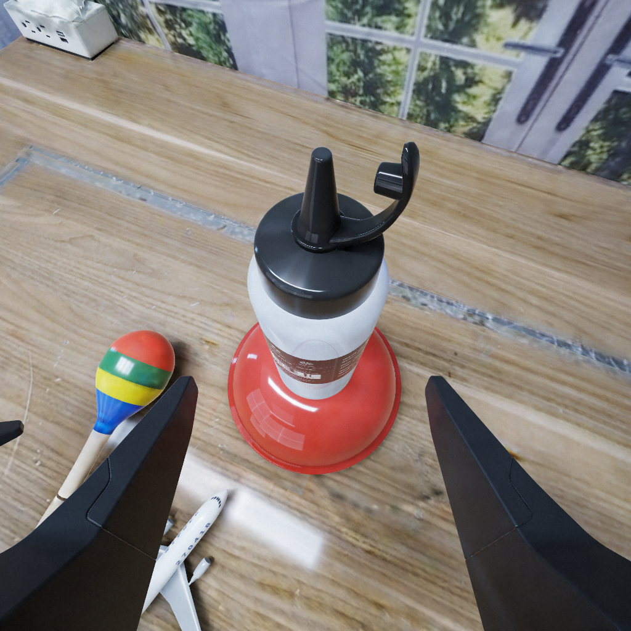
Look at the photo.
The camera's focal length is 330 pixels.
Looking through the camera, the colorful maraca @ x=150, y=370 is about 0.272 m away.
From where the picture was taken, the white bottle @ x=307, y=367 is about 0.162 m away.
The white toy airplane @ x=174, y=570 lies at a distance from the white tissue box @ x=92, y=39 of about 0.713 m.
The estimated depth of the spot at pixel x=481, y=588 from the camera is 0.094 m.
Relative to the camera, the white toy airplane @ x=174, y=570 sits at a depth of 0.241 m.
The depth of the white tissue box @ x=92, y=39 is 0.506 m.
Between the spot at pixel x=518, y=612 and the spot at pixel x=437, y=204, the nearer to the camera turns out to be the spot at pixel x=518, y=612.
